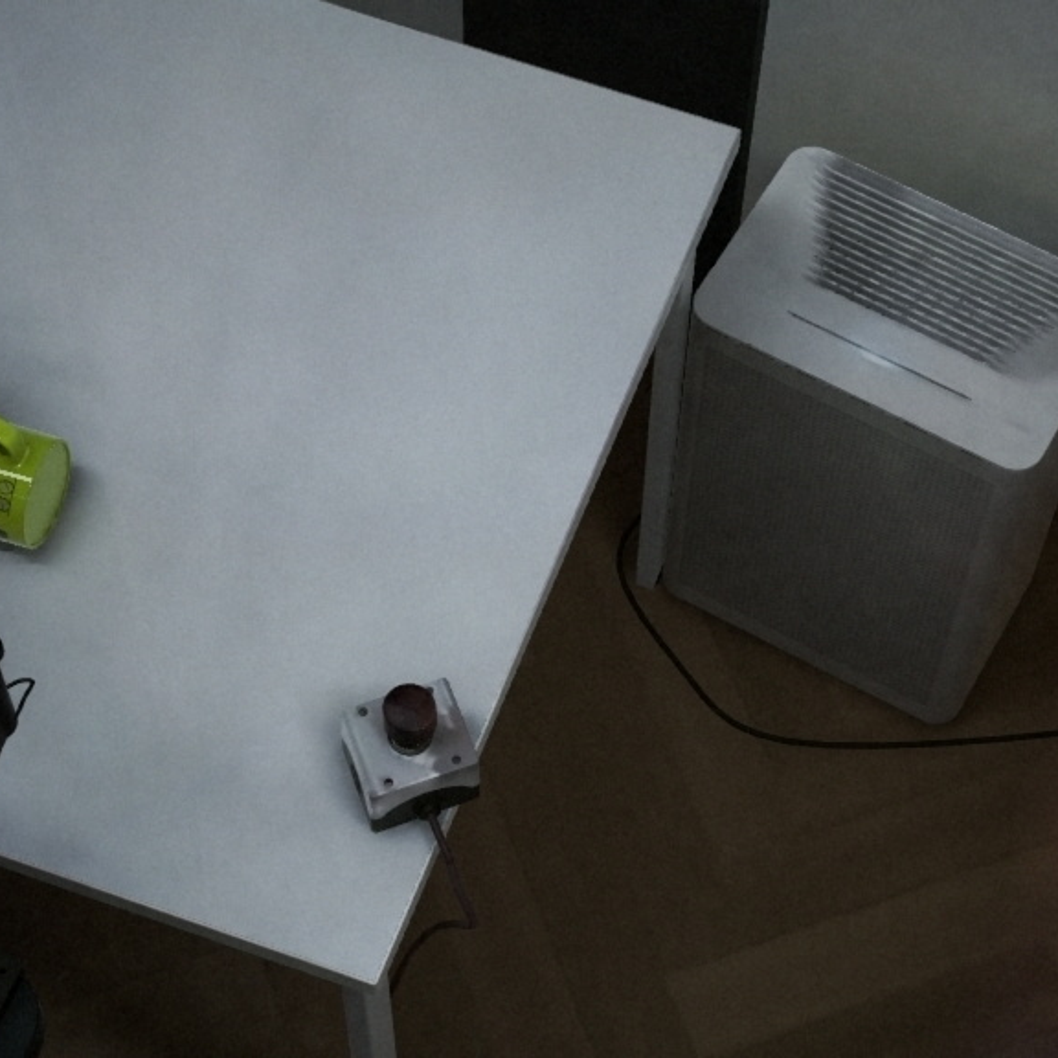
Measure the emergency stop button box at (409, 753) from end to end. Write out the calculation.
Actual span ≈ 8.9 cm
Edge pixels: (351, 774), (468, 733)
Span in pixels = √((468 − 351)² + (774 − 733)²) = 124 px
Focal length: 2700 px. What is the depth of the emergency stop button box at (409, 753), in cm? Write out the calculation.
Depth = focal length × actual span / span in pixels = 2700 × 8.9 / 124 = 193.8 cm
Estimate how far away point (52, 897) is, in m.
2.619
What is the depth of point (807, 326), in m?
2.412
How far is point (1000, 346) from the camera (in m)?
2.438
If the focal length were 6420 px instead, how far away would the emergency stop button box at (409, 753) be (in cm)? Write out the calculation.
Depth = focal length × actual span / span in pixels = 6420 × 8.9 / 124 = 460.8 cm
